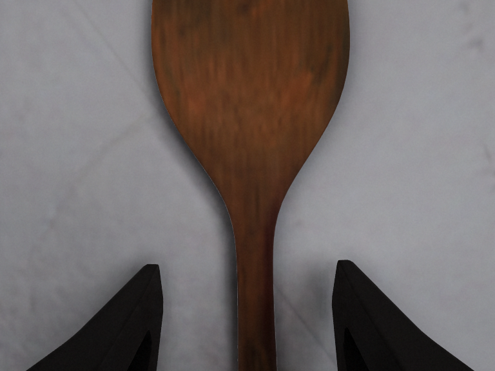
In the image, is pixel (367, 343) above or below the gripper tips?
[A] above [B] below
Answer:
B
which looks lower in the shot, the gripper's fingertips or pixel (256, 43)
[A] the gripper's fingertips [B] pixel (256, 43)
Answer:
A
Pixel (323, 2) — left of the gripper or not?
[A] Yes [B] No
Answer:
B
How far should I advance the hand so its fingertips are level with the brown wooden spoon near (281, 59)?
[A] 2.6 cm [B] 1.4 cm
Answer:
A
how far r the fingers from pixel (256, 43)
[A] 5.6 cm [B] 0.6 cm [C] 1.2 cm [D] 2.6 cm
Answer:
A
